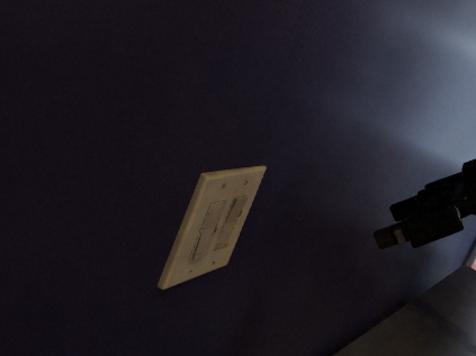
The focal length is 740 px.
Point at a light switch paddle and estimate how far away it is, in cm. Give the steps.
Position in the image: (222, 239)
Edges: (217, 249), (242, 196)
Apparent size = √((242 - 217)² + (249 - 196)²) = 59 px
Actual size ≈ 6.4 cm
Distance = focal length × actual size / apparent size = 740 × 6.4 / 59 = 80.3 cm
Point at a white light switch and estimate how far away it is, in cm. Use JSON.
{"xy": [190, 229], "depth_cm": 70.6}
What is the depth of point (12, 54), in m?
0.429
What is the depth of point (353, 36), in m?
0.852
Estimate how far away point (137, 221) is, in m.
0.632
